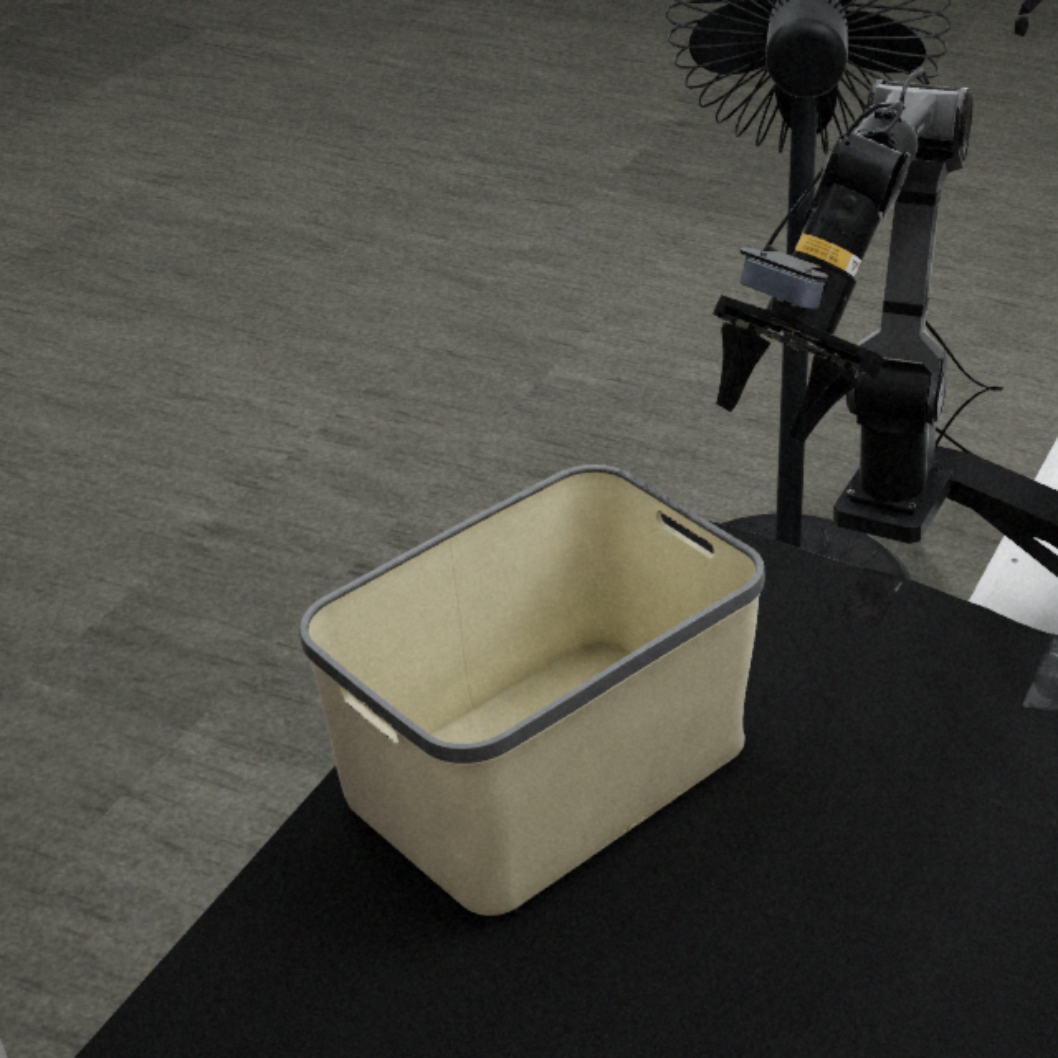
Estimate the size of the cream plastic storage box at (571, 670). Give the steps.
Actual size ≈ 40.5 cm
Endpoints: (344, 793), (763, 567)
Size in pixels = √((763 − 344)² + (793 − 567)²) = 476 px
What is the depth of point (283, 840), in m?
1.510
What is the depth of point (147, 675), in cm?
280.0
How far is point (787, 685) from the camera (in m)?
1.695
